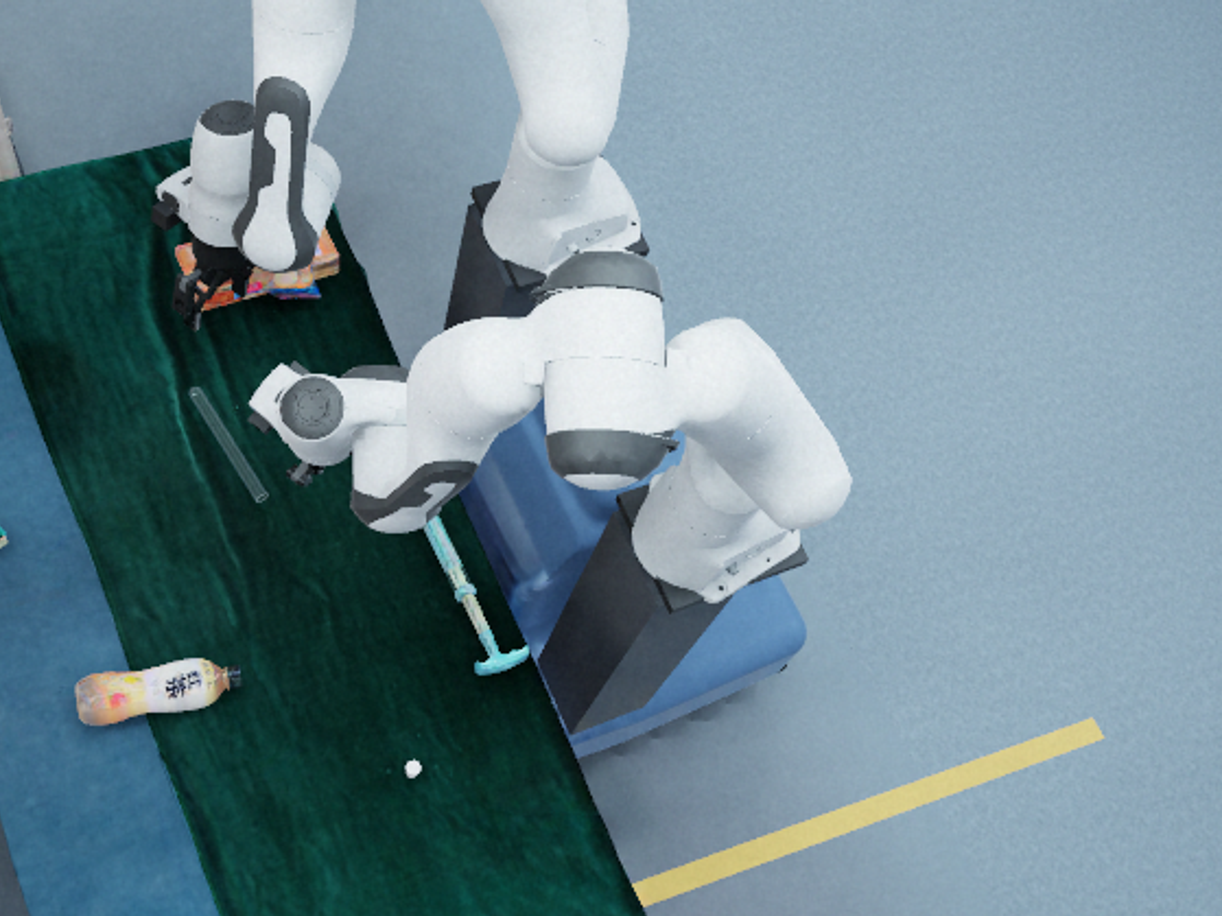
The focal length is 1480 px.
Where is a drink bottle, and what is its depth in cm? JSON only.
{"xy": [95, 694], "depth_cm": 185.9}
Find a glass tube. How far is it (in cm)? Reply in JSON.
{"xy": [208, 407], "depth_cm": 208.9}
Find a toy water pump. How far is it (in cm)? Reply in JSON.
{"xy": [455, 578], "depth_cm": 204.3}
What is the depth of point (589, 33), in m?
1.677
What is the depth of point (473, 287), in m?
2.187
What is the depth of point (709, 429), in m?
1.375
